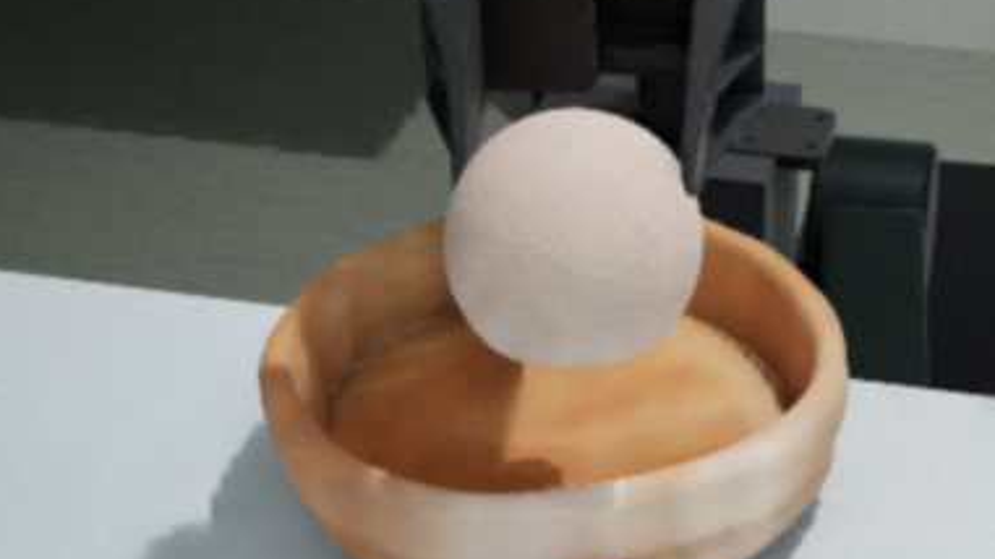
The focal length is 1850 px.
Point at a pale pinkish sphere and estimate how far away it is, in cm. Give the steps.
Position in the image: (526, 218)
Edge pixels: (444, 237), (701, 237)
Size in the image = 701 - 444 = 257 px
Physical size ~ 8.3 cm
Depth = focal length * physical size / size in the image = 1850 * 8.3 / 257 = 59.7 cm
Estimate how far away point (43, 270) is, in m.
2.30
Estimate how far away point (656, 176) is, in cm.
59.2
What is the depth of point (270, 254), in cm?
234.1
